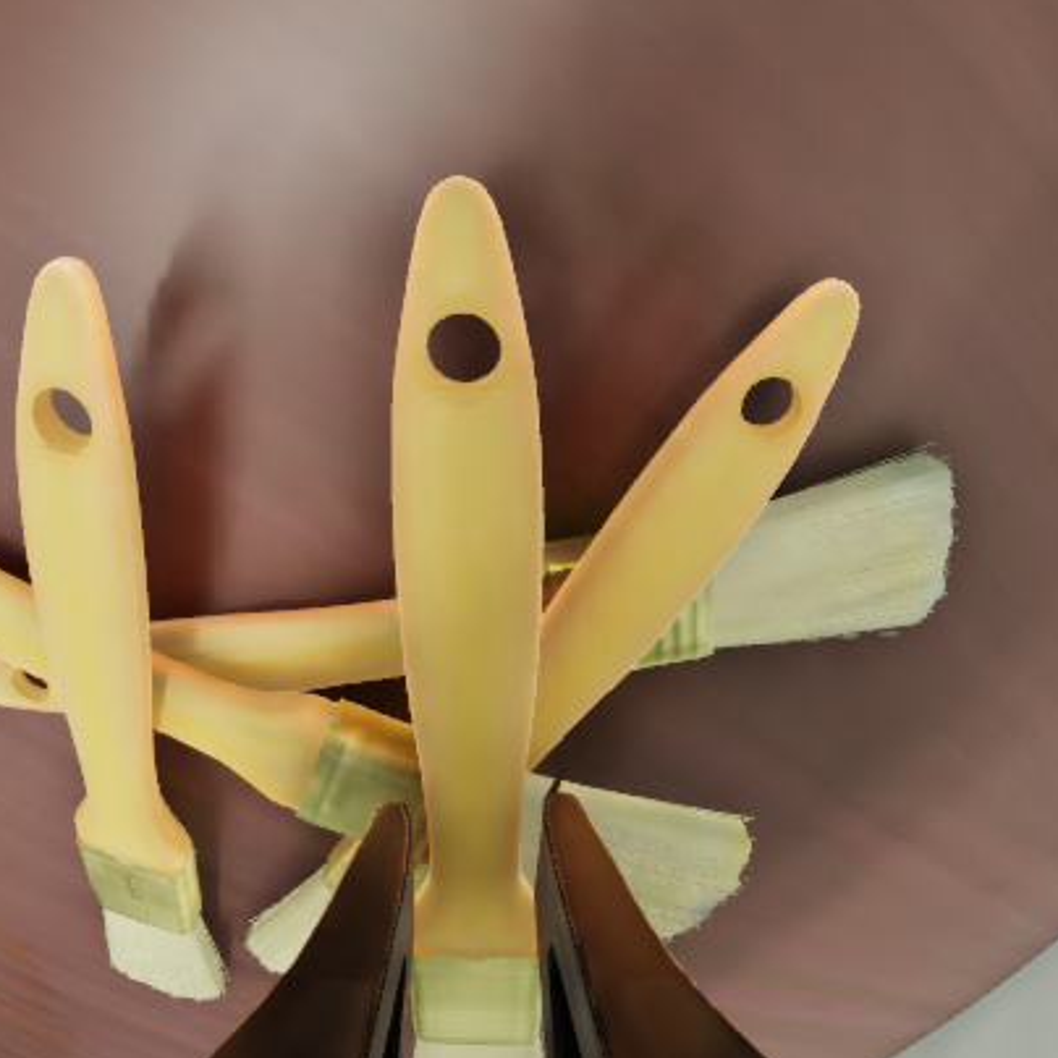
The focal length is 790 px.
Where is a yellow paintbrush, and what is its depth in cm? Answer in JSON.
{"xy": [477, 907], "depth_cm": 9.8}
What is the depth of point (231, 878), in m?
0.149
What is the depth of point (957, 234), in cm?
9.7
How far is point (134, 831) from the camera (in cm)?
11.4
